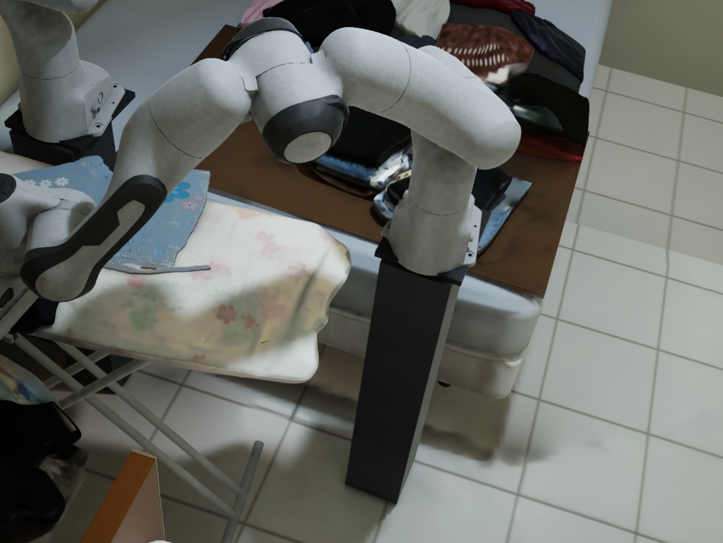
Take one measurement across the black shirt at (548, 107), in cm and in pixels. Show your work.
Physical span ~ 25.3 cm
Opposite edges: (497, 89), (588, 122)
Span in pixels = sqrt((588 - 497)**2 + (122 - 89)**2) = 97 px
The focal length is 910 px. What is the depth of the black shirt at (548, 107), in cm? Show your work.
Depth = focal length * physical span / span in pixels = 910 * 25.3 / 97 = 237.4 cm
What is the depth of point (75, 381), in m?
1.878
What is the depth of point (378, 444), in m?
2.109
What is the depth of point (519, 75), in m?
2.328
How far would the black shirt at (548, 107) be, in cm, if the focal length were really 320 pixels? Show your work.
Depth = focal length * physical span / span in pixels = 320 * 25.3 / 97 = 83.5 cm
